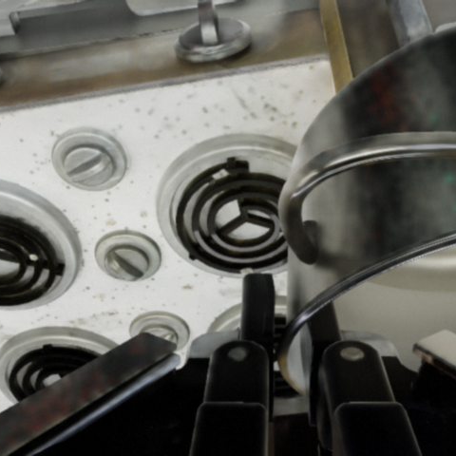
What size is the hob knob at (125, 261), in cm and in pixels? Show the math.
Actual size ~ 3.4 cm
Opposite edges: (105, 256), (148, 267)
Apparent size = sqrt((148 - 105)**2 + (267 - 256)**2) = 44 px
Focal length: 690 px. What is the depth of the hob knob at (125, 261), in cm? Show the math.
Depth = focal length * actual size / apparent size = 690 * 3.4 / 44 = 53.3 cm
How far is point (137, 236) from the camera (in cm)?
54.3
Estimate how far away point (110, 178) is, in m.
0.505
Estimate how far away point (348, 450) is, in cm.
10.7
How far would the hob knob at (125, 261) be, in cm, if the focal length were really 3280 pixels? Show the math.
Depth = focal length * actual size / apparent size = 3280 * 3.4 / 44 = 253.5 cm
